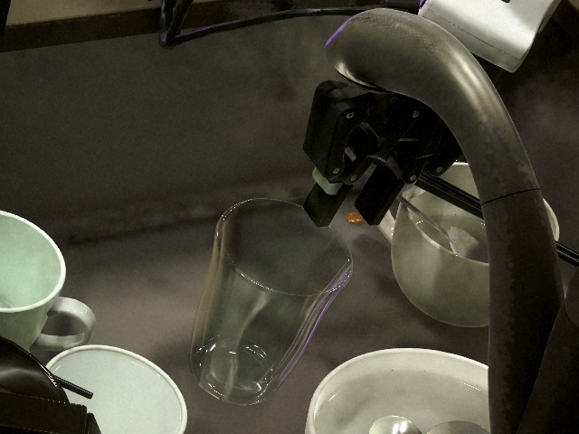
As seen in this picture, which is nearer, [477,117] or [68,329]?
[477,117]

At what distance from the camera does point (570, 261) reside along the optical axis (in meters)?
1.491

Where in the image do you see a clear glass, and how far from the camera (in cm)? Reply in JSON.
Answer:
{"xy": [264, 289], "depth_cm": 134.5}

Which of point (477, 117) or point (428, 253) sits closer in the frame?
point (477, 117)

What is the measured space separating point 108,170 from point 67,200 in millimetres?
34

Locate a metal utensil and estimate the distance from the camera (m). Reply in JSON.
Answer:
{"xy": [456, 239], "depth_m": 1.546}

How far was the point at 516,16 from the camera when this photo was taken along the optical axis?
1238 millimetres

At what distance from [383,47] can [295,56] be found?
1.346ft

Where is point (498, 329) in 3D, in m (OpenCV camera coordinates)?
(0.100, 0.054, 1.077)

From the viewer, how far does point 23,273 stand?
4.615 feet

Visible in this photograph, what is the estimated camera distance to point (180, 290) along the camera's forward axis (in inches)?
58.87

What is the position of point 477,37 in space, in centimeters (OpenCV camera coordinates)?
(10.3, -9.8, 122.8)

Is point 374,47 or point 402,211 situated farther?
point 402,211

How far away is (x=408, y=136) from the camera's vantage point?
135.7 centimetres

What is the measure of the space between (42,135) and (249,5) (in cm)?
15.8

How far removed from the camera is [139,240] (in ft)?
4.978

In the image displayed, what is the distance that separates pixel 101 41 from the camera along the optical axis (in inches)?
55.82

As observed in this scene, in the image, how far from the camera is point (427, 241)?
1.482m

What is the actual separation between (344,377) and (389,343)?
132 mm

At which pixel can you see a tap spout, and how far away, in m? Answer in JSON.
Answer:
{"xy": [422, 50], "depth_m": 1.102}

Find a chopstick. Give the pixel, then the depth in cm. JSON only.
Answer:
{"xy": [443, 193], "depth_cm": 151.4}
